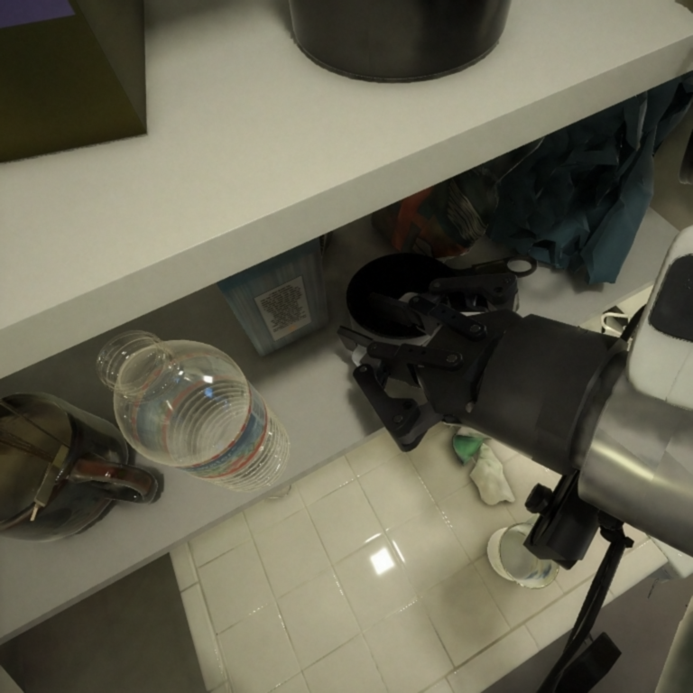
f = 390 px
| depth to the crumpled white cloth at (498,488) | 0.719 meters. |
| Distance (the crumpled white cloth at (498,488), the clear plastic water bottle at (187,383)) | 0.699 meters. |
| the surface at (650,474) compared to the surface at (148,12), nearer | The surface at (650,474). |
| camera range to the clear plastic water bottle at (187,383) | 0.166 meters. |
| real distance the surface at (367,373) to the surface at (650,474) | 0.148 meters. |
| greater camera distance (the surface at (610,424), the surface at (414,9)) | The surface at (610,424). |
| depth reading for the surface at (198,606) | 0.682 meters. |
